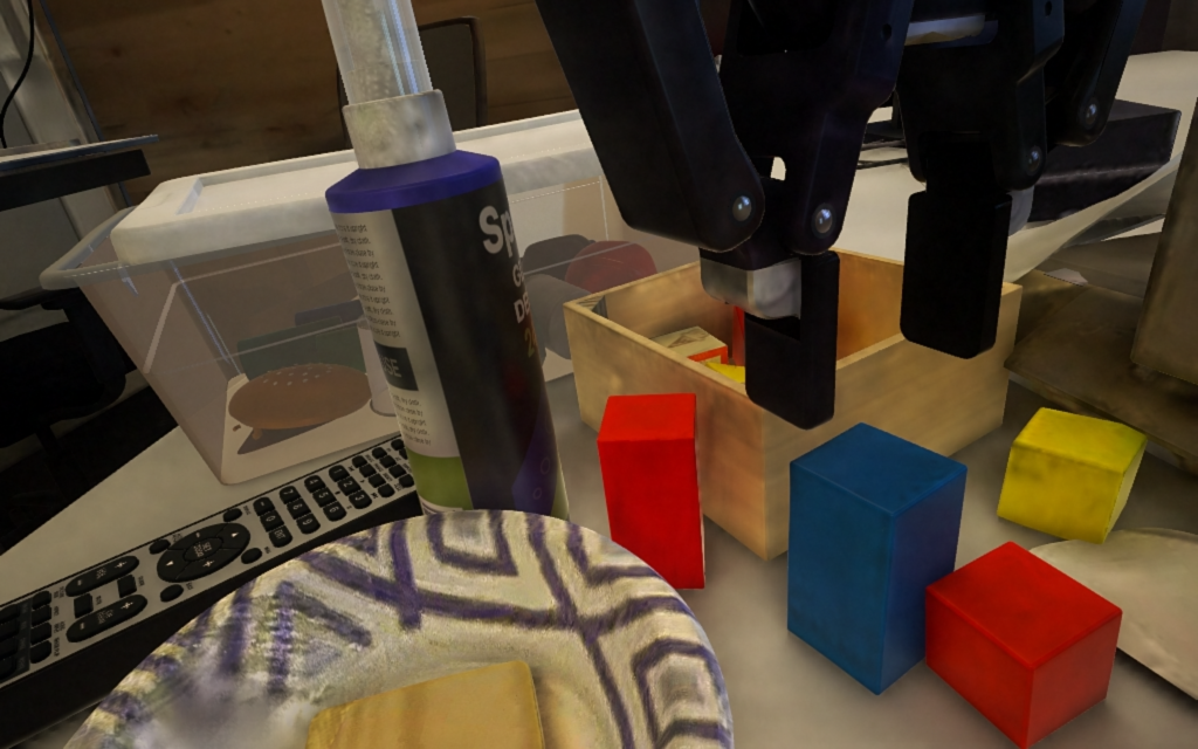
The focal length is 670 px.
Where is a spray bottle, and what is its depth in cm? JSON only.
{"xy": [459, 419], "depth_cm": 20.3}
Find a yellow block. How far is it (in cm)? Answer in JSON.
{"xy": [1074, 461], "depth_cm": 20.7}
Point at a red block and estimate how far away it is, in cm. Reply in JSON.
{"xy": [1039, 629], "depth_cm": 15.4}
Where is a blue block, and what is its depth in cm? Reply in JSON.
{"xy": [894, 513], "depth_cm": 15.3}
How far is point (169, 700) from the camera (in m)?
0.167
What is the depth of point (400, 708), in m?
0.180
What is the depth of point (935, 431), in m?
0.255
